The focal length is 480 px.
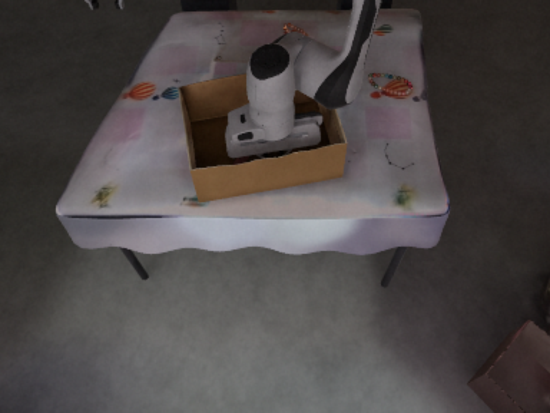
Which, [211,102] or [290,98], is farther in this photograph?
[211,102]

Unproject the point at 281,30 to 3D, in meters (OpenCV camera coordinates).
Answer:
(0.017, -0.472, 1.295)

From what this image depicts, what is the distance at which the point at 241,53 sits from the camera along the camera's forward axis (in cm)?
125.8

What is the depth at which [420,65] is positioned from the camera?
1218mm

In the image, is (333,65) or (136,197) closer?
(333,65)

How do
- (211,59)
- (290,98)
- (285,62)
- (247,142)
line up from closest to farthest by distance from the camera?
(285,62) → (290,98) → (247,142) → (211,59)

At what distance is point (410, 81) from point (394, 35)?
0.517ft

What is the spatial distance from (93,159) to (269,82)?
0.52 metres

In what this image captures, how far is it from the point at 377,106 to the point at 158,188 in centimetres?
54.8

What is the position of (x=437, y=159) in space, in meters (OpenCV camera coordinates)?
(0.355, -0.102, 1.067)

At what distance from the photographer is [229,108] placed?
3.715ft

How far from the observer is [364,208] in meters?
1.01

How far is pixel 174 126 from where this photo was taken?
1141 millimetres

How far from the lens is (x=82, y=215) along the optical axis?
1029 mm

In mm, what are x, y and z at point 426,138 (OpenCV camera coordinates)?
(341, -154, 1102)

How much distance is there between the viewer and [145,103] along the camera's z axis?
1181 millimetres

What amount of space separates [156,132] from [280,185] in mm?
335

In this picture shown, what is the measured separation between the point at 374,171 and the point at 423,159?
11.1 cm

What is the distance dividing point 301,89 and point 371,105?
12.37 inches

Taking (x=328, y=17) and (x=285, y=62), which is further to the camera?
(x=328, y=17)

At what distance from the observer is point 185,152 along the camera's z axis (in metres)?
1.10

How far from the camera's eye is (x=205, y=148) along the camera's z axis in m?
1.10

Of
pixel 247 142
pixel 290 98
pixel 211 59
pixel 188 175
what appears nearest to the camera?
pixel 290 98
